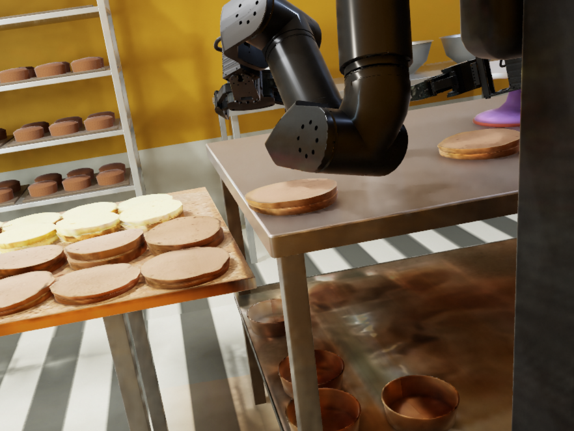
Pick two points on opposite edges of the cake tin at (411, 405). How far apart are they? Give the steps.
Real size ≈ 14.2 cm
Edge pixels: (383, 405), (457, 405)
Apparent size = 457 - 383 = 74 px
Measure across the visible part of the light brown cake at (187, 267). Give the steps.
Real size ≈ 15.4 cm
Edge pixels: (143, 276), (229, 260)
Apparent size = sqrt((229 - 143)^2 + (276 - 260)^2) = 87 px
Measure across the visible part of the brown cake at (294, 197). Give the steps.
Real size ≈ 15.9 cm
Edge pixels: (247, 204), (337, 191)
Apparent size = sqrt((337 - 247)^2 + (204 - 191)^2) = 91 px
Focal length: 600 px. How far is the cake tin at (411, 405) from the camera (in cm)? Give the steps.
Distance = focal length * real size / apparent size = 600 * 14.2 / 74 = 115.1 cm
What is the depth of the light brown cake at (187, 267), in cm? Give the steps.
Distance = focal length * real size / apparent size = 600 * 15.4 / 87 = 106.2 cm
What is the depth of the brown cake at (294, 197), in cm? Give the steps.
Distance = focal length * real size / apparent size = 600 * 15.9 / 91 = 104.8 cm
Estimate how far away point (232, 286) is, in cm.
101.7
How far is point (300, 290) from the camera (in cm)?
97.9
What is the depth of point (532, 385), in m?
0.820
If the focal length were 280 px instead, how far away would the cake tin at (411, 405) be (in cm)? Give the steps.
Distance = focal length * real size / apparent size = 280 * 14.2 / 74 = 53.7 cm
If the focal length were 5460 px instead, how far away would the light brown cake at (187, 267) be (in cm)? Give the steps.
Distance = focal length * real size / apparent size = 5460 * 15.4 / 87 = 966.5 cm
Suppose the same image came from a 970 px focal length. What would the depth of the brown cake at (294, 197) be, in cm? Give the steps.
Distance = focal length * real size / apparent size = 970 * 15.9 / 91 = 169.5 cm
